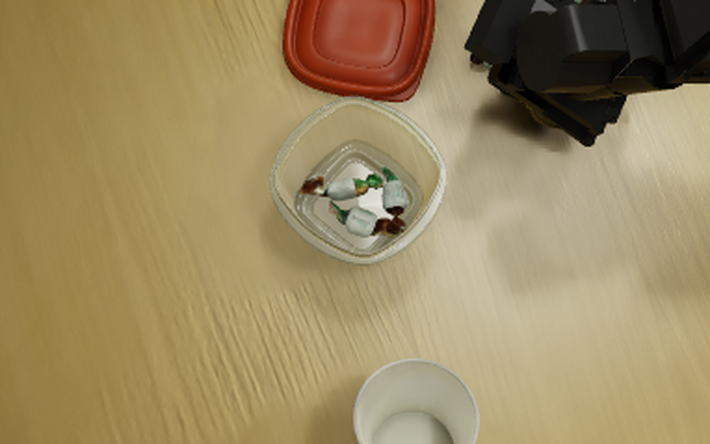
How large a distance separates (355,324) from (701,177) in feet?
0.948

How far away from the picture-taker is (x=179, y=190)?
7.728 ft

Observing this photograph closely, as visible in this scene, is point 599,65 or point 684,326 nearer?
point 599,65

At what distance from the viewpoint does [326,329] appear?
2.322 m

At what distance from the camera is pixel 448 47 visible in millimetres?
2392

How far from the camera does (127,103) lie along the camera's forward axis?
2.377m

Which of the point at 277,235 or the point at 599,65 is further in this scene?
the point at 277,235

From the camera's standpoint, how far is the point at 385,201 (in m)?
2.332

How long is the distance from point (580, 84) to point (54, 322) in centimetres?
45.4

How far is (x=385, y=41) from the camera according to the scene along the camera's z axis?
7.827ft

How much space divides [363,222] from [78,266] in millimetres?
218

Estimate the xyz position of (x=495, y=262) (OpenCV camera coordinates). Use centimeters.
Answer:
(10.6, 3.1, 233.8)

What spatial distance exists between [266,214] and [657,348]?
1.025ft

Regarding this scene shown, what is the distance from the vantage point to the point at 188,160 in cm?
236.3

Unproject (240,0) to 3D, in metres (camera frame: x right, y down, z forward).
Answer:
(-0.089, -0.172, 2.403)

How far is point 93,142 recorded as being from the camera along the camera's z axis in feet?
7.767
